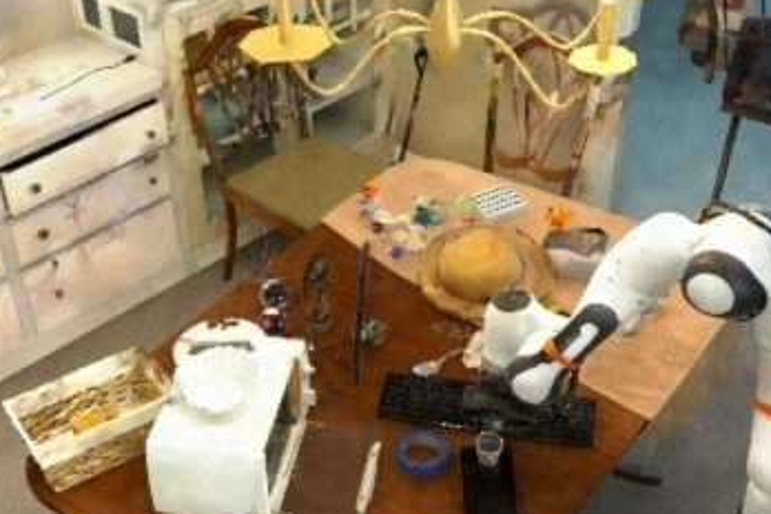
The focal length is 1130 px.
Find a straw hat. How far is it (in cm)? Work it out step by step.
Pixel: (473, 275)
Edge pixels: (420, 287), (542, 250)
Span in pixels = sqrt((542 - 420)^2 + (287 - 250)^2) = 127 px
Real span: about 30.7 cm
Distance = focal length * real span / span in pixels = 1130 * 30.7 / 127 = 273.2 cm
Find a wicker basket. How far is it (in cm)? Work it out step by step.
Pixel: (29, 413)
Edge pixels: (77, 372), (119, 462)
Span in pixels = sqrt((119 - 77)^2 + (462 - 372)^2) = 99 px
Real span: about 21.2 cm
Distance = focal length * real span / span in pixels = 1130 * 21.2 / 99 = 242.0 cm
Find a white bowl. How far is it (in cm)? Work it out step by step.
Pixel: (211, 382)
Edge pixels: (182, 396), (256, 359)
Span in pixels = sqrt((256 - 182)^2 + (396 - 359)^2) = 83 px
Real span: about 16.1 cm
Distance = focal length * real span / span in pixels = 1130 * 16.1 / 83 = 219.2 cm
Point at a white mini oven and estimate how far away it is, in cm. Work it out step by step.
Pixel: (280, 468)
Edge pixels: (159, 416), (378, 449)
Span in pixels = sqrt((378 - 159)^2 + (449 - 416)^2) = 221 px
Real span: about 45.5 cm
Distance = focal length * real span / span in pixels = 1130 * 45.5 / 221 = 232.6 cm
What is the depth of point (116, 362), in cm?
241.0
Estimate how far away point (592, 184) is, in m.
3.92
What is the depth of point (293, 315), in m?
2.69
